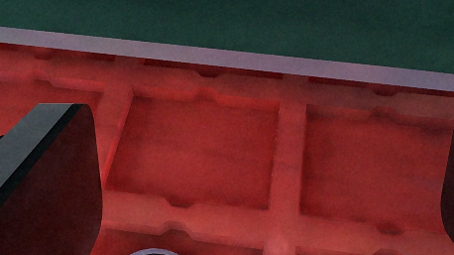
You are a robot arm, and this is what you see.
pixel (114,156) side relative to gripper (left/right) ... Left.
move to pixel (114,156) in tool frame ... Left 2.8 inches, down 3.6 inches, forward 7.8 inches.
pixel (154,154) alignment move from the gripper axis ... Left 1.9 inches, down 3.5 inches.
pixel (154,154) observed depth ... 11.7 inches.
